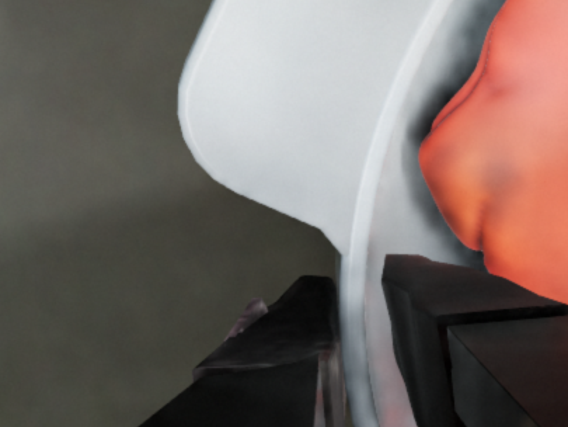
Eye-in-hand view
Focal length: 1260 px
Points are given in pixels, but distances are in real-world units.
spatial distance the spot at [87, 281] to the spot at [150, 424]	9 centimetres
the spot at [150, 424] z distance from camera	10 centimetres
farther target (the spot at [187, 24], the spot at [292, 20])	The spot at [187, 24]
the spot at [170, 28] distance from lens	18 centimetres
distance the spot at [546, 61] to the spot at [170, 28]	6 centimetres
